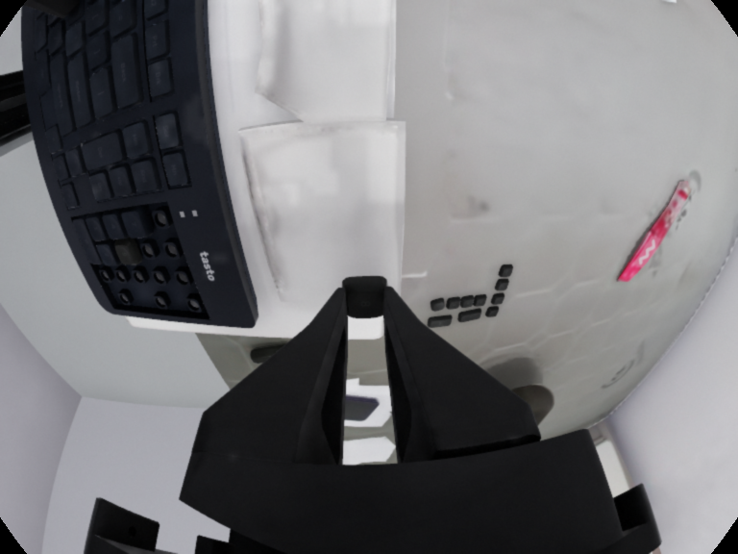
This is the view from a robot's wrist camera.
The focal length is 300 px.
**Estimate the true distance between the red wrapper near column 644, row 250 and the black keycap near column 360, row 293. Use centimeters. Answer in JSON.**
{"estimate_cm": 55.7}

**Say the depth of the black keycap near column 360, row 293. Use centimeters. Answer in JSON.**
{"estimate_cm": 11.1}

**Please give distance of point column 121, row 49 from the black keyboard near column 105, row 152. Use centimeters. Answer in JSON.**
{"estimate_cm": 5.3}

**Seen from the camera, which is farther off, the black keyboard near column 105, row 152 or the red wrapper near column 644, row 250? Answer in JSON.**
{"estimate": "red wrapper"}

